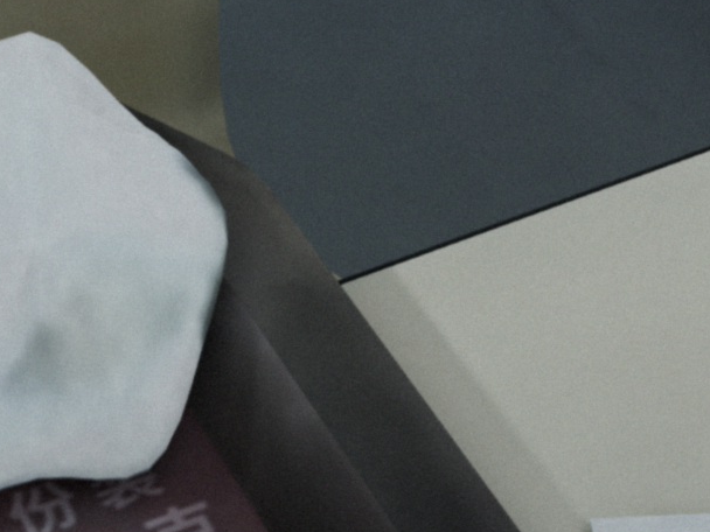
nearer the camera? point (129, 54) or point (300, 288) point (300, 288)
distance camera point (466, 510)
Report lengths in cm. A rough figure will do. 38
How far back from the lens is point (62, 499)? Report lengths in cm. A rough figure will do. 40
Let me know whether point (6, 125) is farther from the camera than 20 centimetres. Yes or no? Yes
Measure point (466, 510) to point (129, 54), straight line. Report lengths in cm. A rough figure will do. 44
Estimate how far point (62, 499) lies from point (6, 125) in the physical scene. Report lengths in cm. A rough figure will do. 9
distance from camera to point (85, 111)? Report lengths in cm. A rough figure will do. 42
